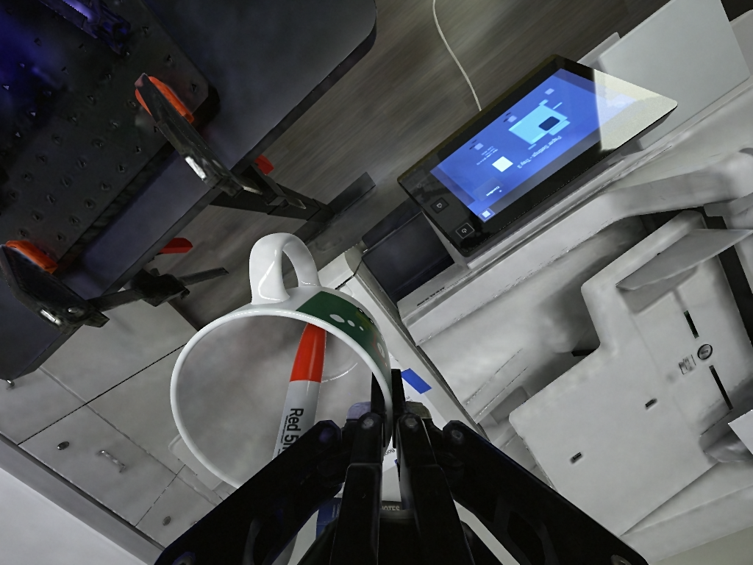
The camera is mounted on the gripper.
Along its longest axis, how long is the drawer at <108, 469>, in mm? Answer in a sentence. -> Along its longest axis, the drawer at <108, 469> measures 442 millimetres.
